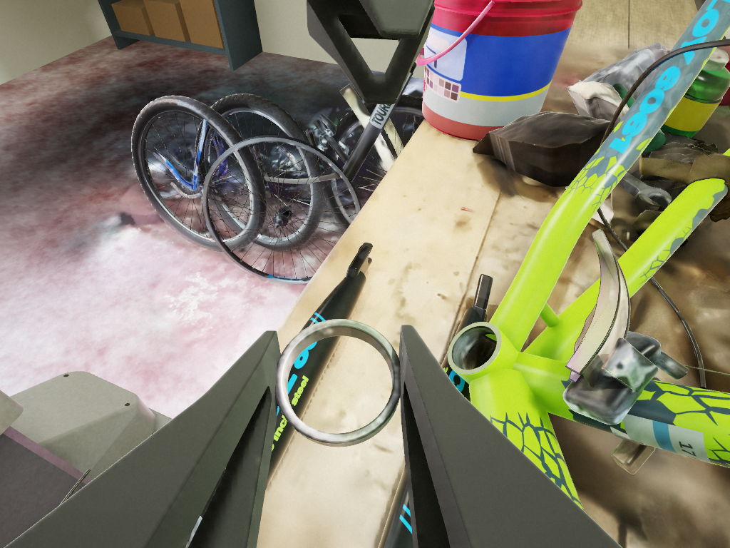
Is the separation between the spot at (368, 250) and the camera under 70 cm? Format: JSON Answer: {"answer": true}
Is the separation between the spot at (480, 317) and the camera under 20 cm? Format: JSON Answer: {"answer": false}
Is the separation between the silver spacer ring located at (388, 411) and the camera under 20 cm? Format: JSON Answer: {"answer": true}
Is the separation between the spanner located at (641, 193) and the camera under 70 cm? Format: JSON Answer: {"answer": true}
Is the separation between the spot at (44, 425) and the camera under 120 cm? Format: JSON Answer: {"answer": true}
